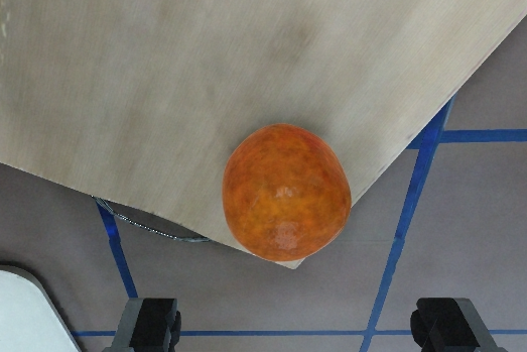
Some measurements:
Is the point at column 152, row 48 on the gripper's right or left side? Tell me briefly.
Left, that's it.
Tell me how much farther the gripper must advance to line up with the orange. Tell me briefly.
62 millimeters more.
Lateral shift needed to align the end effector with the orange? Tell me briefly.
Best guess: 8 millimeters right.
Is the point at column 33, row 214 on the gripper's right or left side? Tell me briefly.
The point at column 33, row 214? left.
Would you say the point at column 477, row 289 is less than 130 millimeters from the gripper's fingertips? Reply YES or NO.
NO
